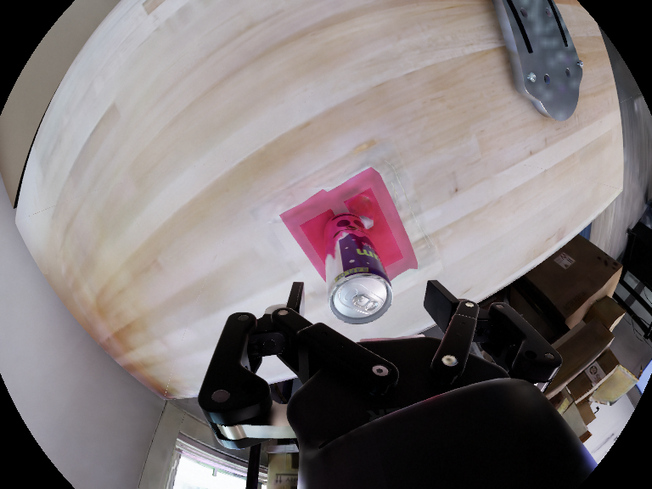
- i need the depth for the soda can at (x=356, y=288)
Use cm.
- Approx. 17.8 cm.
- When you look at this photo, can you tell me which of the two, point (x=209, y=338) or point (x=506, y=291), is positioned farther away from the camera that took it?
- Point (x=506, y=291).
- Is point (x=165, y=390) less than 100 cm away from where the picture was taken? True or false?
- True.
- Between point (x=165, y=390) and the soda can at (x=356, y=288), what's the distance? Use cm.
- Approx. 74.7 cm.
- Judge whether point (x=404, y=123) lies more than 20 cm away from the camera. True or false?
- True.
